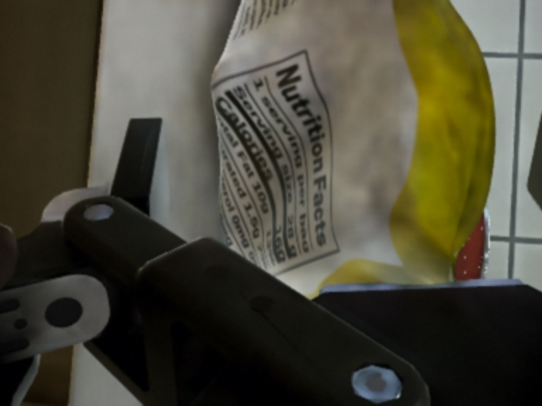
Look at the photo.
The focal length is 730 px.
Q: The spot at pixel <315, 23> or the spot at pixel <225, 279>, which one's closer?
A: spot at pixel <225, 279>
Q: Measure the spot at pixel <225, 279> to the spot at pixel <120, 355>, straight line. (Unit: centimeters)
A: 3.5
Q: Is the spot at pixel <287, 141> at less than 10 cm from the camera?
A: No.
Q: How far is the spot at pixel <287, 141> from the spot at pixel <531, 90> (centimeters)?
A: 70.2
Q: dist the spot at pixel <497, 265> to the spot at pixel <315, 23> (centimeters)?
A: 68.7
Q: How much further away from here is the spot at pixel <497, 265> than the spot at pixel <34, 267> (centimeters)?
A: 67.4
